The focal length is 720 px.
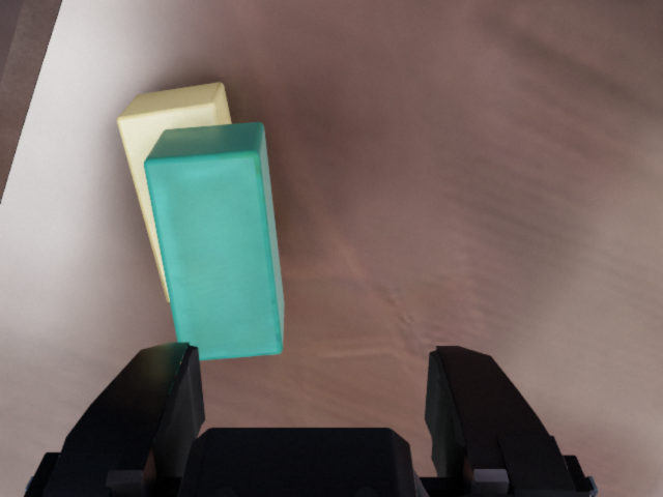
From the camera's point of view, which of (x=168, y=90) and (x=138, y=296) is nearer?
(x=168, y=90)

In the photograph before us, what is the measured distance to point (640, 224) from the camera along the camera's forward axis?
256mm

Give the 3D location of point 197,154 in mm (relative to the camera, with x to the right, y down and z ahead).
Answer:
(-33, -23, 180)

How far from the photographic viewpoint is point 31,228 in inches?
9.73

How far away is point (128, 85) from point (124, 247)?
0.06m

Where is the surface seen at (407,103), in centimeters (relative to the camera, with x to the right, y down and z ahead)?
(2.5, -4.7, 23.4)

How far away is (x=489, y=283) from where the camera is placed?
0.864ft

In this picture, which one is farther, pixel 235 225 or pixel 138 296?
pixel 138 296

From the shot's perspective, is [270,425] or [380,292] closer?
[380,292]

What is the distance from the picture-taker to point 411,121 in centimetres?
23.7

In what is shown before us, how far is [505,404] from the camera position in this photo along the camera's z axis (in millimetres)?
137

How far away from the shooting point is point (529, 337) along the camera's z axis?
10.79 inches

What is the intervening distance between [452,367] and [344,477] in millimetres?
69

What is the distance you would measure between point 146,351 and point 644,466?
0.779 ft

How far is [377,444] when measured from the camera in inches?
3.54

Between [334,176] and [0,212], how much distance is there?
113mm

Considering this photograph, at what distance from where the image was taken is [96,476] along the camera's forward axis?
11.8cm
